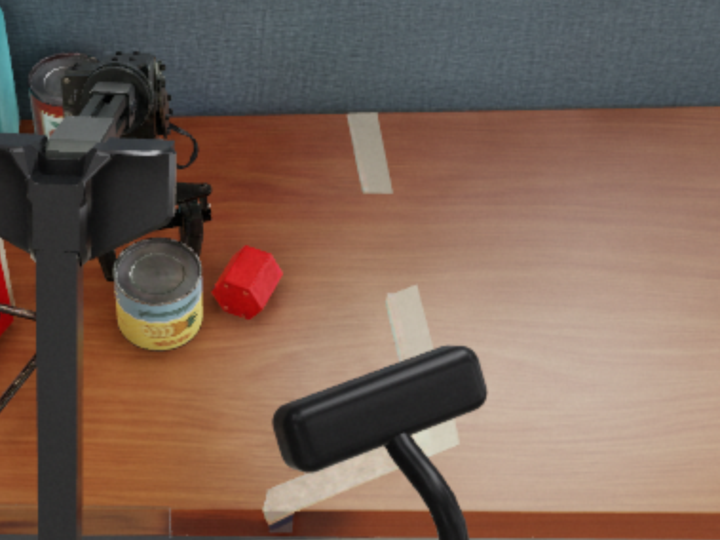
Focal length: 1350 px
(1) From the camera, how far is the red hexagonal block at pixel (x=261, y=270)? Roughly is fine. Tell me briefly.
Solution: Close to 103 centimeters.
(2) From the camera, how far is the surface at (x=261, y=379)? Roughly is fine. Tell me briefly.
Solution: Close to 100 centimeters.
(3) From the camera, how far is the surface at (x=472, y=525)? Roughly is fine. Tell me briefly.
Solution: Close to 96 centimeters.
